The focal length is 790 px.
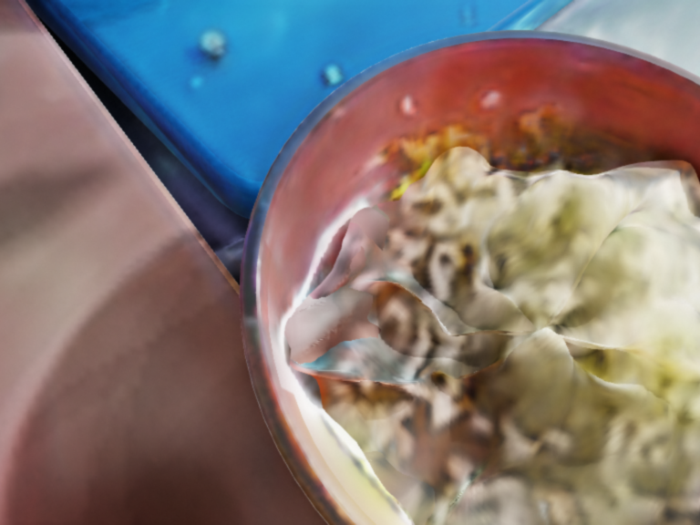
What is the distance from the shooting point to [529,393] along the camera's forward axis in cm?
21.8

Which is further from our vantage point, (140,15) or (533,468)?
(140,15)

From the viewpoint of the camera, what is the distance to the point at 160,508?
0.694ft

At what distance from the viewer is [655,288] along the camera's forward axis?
0.221m

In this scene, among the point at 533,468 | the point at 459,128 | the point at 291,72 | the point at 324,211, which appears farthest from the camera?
the point at 291,72

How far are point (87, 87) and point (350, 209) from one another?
102mm

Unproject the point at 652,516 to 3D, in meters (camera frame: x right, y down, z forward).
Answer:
(0.079, 0.067, 0.203)

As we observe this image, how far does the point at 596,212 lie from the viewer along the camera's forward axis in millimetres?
229

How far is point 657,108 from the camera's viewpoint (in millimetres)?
251

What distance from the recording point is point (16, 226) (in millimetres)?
245

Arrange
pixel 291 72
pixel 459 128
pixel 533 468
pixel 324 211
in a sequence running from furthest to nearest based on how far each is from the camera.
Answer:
pixel 291 72, pixel 459 128, pixel 324 211, pixel 533 468

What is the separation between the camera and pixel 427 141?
0.837 ft

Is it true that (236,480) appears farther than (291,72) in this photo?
No

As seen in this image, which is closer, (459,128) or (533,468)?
(533,468)

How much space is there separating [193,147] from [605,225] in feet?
0.447

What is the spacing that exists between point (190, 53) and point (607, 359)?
0.577ft

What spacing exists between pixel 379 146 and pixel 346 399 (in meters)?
0.080

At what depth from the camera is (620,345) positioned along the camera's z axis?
0.211 m

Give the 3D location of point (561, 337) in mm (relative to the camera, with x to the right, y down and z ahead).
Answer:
(58, 21, 215)

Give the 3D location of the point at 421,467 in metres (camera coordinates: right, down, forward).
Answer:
(0.020, 0.057, 0.218)

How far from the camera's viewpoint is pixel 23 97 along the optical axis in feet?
0.873

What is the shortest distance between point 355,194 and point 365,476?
0.086 m

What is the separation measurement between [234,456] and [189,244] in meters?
0.068
